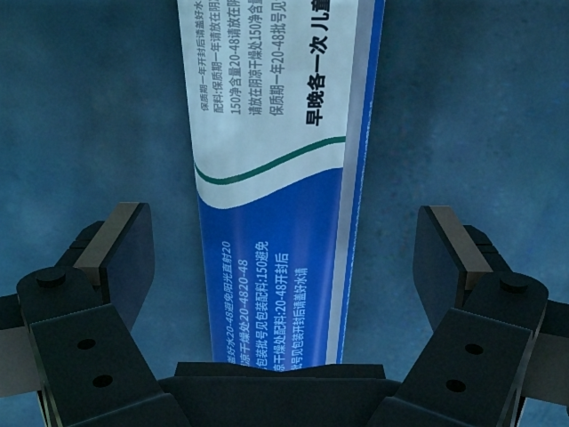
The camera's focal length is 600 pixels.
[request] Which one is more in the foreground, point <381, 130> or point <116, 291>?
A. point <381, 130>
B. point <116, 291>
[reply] B. point <116, 291>
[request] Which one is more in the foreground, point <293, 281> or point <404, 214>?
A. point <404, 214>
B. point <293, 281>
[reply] B. point <293, 281>
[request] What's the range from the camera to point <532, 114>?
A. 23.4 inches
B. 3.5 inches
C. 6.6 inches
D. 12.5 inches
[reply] C. 6.6 inches
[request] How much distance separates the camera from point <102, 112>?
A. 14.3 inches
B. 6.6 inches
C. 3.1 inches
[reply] B. 6.6 inches
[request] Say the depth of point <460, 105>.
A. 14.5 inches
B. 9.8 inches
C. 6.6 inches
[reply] C. 6.6 inches
